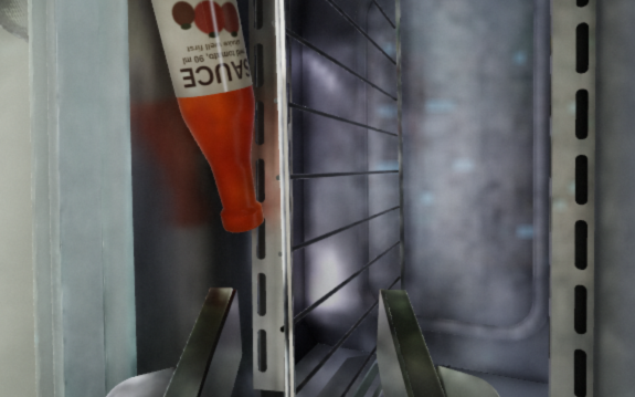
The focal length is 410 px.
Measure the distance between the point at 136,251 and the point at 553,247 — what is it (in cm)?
16.0

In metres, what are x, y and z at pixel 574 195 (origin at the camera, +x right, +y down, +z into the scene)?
(0.101, -0.001, 0.161)

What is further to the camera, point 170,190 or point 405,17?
point 405,17

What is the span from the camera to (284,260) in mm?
109

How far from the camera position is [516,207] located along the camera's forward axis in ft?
0.706

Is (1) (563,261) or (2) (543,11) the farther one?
(2) (543,11)

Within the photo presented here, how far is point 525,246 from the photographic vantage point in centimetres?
21.5

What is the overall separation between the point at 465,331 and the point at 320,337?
0.292 feet

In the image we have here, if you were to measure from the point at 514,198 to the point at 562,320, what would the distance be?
68 mm

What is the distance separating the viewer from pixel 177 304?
0.164 metres

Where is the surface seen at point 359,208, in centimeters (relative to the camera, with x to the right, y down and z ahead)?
(2.5, 0.6, 24.8)

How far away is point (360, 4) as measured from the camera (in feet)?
0.783

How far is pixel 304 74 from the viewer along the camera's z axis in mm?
259

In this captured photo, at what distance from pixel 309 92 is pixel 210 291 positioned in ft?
0.580

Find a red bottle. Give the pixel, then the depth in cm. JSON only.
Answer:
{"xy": [208, 100], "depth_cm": 14.6}

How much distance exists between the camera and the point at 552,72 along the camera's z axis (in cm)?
16.2

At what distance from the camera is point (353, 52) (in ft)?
0.801
